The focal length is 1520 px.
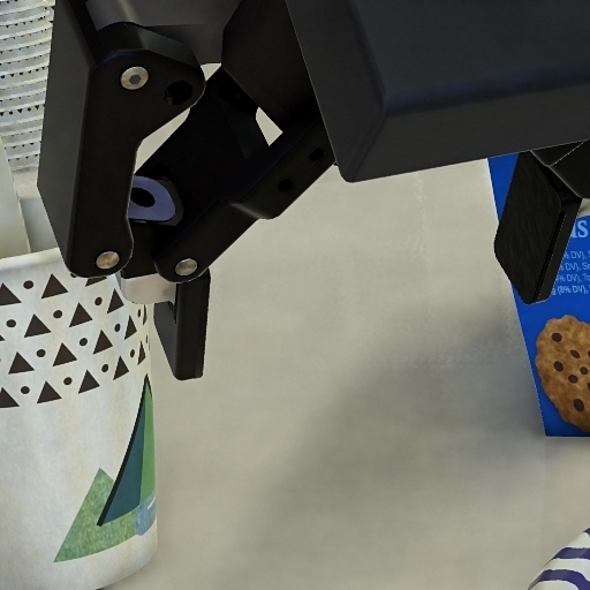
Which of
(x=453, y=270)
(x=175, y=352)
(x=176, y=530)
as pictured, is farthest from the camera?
(x=453, y=270)

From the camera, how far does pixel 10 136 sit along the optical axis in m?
1.159

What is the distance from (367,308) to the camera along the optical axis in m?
0.718

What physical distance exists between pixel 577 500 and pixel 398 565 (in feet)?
0.222

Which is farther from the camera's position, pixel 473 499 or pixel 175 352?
pixel 473 499

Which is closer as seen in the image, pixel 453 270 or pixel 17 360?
pixel 17 360

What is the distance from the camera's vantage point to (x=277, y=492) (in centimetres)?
52.9

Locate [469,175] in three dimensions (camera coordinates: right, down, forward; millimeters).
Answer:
(109, -75, 952)

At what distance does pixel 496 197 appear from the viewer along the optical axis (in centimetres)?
52.2

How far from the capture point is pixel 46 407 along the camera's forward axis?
447mm

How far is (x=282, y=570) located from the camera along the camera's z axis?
0.472 metres

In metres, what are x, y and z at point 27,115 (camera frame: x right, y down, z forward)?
(-0.204, -0.137, 1.159)

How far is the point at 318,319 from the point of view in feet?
2.332

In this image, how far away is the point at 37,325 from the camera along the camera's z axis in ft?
1.435

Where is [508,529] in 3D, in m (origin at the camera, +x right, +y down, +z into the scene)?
(0.067, 0.074, 0.479)

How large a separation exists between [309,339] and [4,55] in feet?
1.798

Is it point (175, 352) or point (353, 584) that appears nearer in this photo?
point (175, 352)

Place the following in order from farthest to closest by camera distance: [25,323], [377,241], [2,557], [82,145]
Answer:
[377,241]
[2,557]
[25,323]
[82,145]

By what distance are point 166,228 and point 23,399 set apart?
144 millimetres

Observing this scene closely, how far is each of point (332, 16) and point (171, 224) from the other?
13.6cm

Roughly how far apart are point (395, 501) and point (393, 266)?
0.283m

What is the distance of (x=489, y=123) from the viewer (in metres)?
0.191

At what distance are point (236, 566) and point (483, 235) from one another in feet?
1.228
